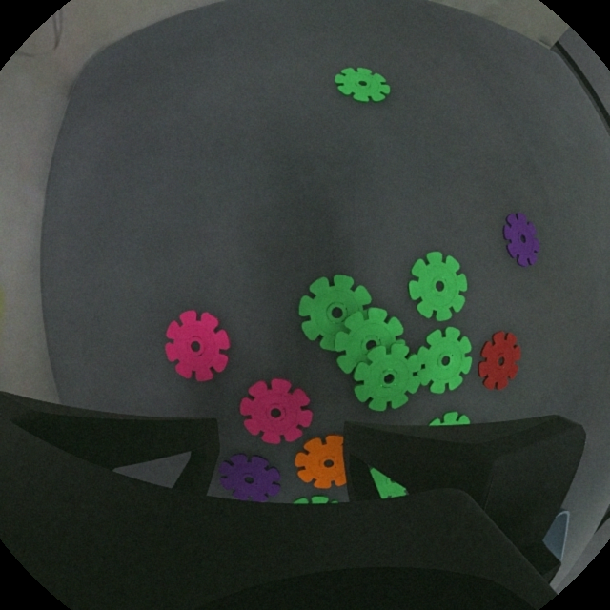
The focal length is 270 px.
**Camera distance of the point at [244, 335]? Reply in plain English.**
The estimated depth of the point at [244, 335] from the camera is 11.4 centimetres.

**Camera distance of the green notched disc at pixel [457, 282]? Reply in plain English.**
The estimated depth of the green notched disc at pixel [457, 282] from the camera is 11.2 centimetres.

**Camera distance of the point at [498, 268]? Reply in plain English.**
The estimated depth of the point at [498, 268] from the camera is 11.5 centimetres.

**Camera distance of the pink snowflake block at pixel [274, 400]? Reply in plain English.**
The estimated depth of the pink snowflake block at pixel [274, 400] from the camera is 11.2 centimetres.

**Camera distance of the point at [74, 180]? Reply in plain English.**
The estimated depth of the point at [74, 180] from the camera is 11.3 centimetres.

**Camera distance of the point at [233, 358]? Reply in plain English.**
The estimated depth of the point at [233, 358] from the camera is 11.4 centimetres.

